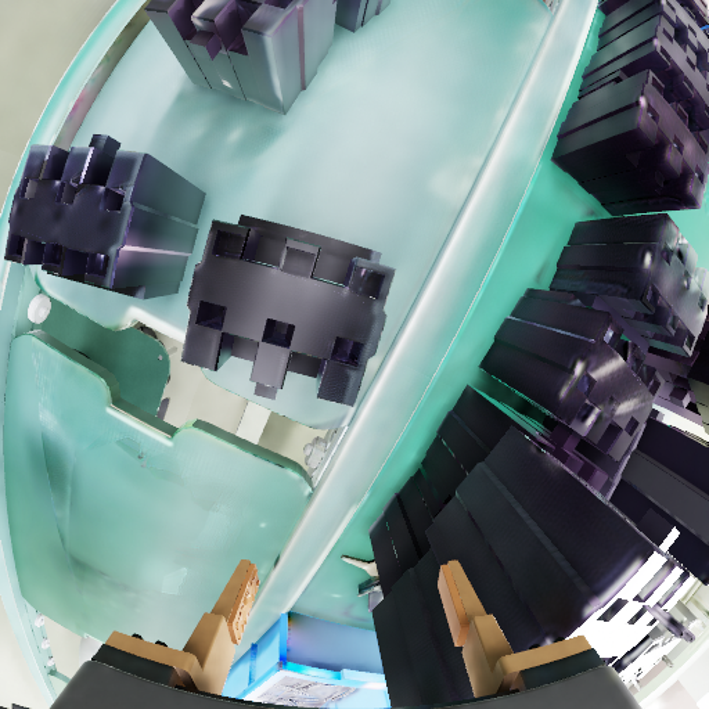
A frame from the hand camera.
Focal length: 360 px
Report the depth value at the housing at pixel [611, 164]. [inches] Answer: 9.5 in
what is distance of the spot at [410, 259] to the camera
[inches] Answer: 12.4 in
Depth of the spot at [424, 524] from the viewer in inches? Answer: 11.4 in
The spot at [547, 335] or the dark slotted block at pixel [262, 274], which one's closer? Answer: the dark slotted block at pixel [262, 274]
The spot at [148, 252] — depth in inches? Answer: 8.3 in
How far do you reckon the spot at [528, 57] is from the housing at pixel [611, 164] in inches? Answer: 6.6 in
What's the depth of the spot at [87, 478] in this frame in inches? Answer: 12.9 in
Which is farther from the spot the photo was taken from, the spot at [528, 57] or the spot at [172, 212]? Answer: the spot at [528, 57]
